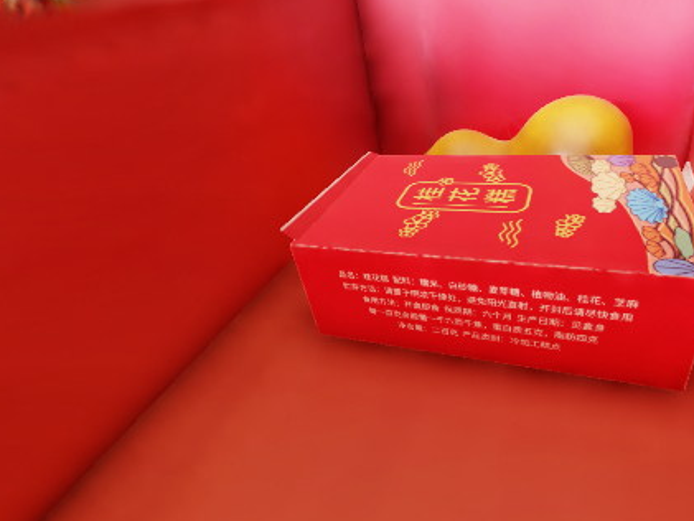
Which one is deeper in the image, pixel (205, 155) or the small red printed box near (495, 249)?
pixel (205, 155)
Of pixel (635, 12) and pixel (226, 396), which sits deeper in the scene?
pixel (635, 12)
Pixel (12, 340) or pixel (164, 73), which one's closer?
pixel (12, 340)
Pixel (12, 366) — depth? [cm]
12.3
So how far away from us is pixel (398, 291) in this picture? [cm]
13.8
what is distance between the small red printed box near (495, 249) and pixel (635, 12)
[cm]
15.6
Give an estimate of the distance between pixel (12, 366) and pixel (205, 155). [cm]
8.6
